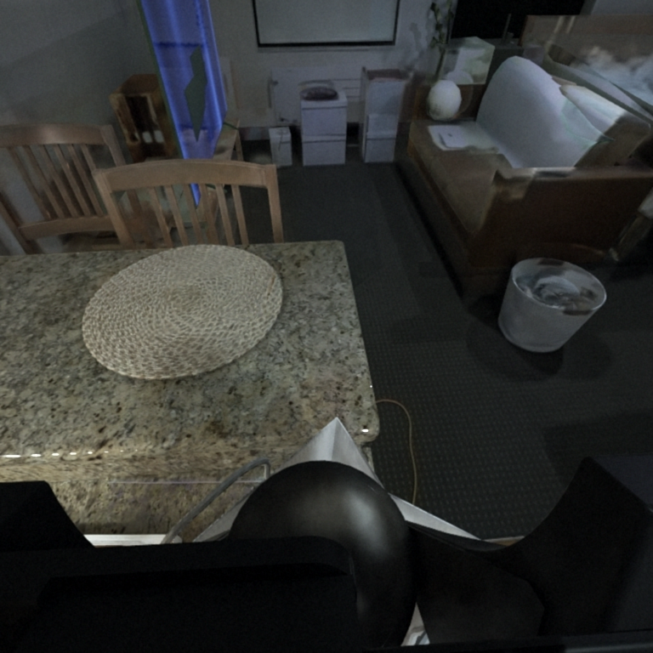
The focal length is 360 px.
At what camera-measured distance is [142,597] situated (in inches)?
1.33

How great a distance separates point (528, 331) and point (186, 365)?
170.0 centimetres

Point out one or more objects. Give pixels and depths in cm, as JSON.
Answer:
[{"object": "frosted white bin", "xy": [546, 309], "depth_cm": 163.1}, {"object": "round placemat", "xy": [206, 309], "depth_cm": 69.5}, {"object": "chair", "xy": [28, 135], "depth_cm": 114.0}]

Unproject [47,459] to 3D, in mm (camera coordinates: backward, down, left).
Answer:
(-509, 189, 396)

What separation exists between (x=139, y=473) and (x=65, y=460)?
11.4cm

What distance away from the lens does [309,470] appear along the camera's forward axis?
135 mm

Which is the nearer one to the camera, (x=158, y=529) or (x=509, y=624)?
(x=509, y=624)

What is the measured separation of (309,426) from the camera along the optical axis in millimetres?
532

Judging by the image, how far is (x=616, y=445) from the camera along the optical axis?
4.991 feet

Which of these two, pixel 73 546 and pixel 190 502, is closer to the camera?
pixel 73 546

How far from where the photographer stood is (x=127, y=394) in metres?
0.570

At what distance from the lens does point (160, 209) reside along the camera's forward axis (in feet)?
3.313

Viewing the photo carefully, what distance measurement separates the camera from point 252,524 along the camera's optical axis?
12.5 centimetres

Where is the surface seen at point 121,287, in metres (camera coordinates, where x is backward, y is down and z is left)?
(-0.737, -0.080, 0.422)

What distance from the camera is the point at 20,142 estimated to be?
45.14 inches

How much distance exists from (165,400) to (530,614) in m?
0.581

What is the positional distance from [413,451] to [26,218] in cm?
183.3
